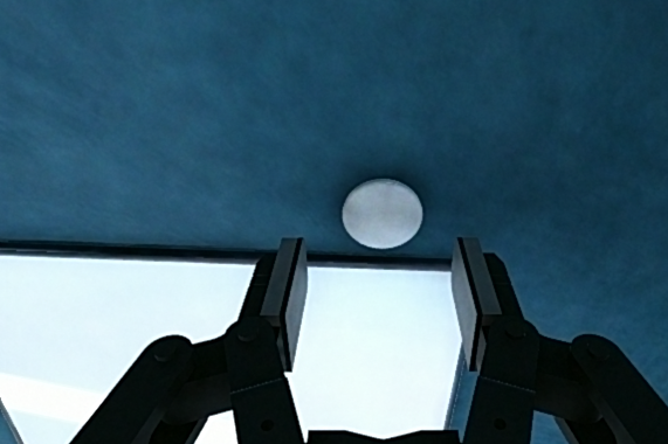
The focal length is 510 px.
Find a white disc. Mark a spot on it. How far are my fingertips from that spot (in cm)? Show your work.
Where the fingertips would meet: pixel (379, 266), depth ~ 16.6 cm
White disc: pixel (390, 221), depth ~ 18.2 cm
Ahead = object depth - fingertip depth = 18.2 - 16.6 = 1.6 cm
Right of the fingertips ~ 0.4 cm
Down from the fingertips ~ -1.4 cm
Total distance = sqrt(ahead**2 + right**2 + down**2) = sqrt(1.6**2 + 0.4**2 + (-1.4)**2) = 2.2 cm
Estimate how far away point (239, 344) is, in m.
0.123
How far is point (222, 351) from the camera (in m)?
0.127
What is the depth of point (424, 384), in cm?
23.9
